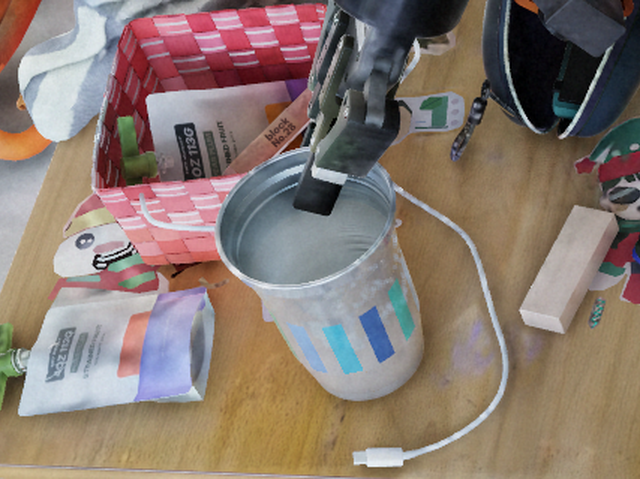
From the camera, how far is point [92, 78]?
1.56 m
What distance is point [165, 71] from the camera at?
1.50 m
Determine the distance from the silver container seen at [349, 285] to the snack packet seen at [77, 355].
0.22 m
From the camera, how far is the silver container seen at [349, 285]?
1.27 m
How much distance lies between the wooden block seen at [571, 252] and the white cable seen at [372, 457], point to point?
0.16 m
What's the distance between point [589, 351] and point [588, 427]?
0.05 m
